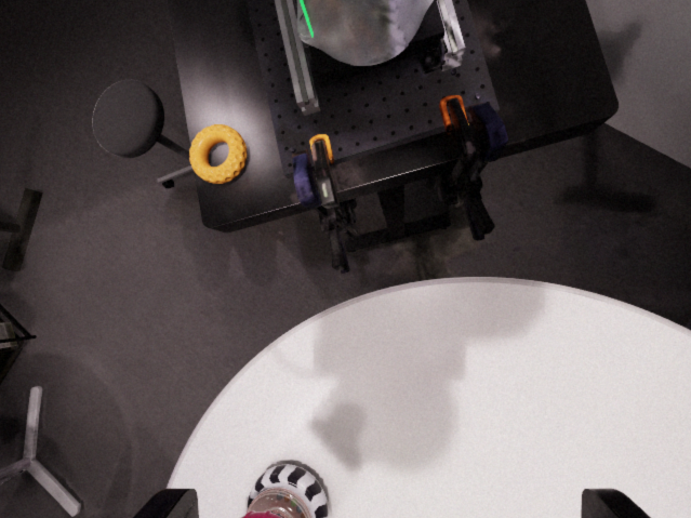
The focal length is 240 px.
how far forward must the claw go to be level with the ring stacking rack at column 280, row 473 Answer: 22.6 cm
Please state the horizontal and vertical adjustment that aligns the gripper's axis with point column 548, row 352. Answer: 20.8 cm to the right, 4.9 cm down
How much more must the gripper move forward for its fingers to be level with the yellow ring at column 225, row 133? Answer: 30.1 cm
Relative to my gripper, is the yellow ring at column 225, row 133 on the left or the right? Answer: Left
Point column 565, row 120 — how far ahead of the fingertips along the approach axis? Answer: 26.2 cm
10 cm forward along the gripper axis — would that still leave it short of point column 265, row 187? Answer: Yes
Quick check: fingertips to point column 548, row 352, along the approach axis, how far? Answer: 22.2 cm
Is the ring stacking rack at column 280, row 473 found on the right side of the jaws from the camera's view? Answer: No
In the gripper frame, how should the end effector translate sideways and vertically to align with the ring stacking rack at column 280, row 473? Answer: 11.7 cm to the left, 20.4 cm down
